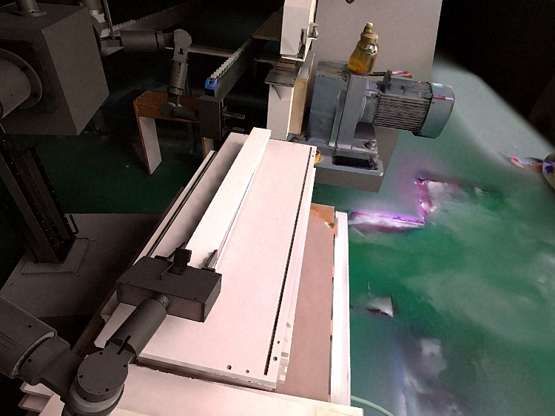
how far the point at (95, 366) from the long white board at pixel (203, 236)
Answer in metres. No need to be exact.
0.3 meters
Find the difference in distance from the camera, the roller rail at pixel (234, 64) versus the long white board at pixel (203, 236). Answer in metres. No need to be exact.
0.8 meters
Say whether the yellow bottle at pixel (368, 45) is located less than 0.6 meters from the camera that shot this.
no
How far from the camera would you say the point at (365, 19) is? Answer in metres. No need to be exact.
1.6 meters
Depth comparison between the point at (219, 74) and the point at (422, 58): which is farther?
the point at (422, 58)
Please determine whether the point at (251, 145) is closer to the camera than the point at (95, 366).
no
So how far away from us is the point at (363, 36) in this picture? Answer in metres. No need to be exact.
1.4 meters
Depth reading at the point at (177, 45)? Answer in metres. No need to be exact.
1.2 meters
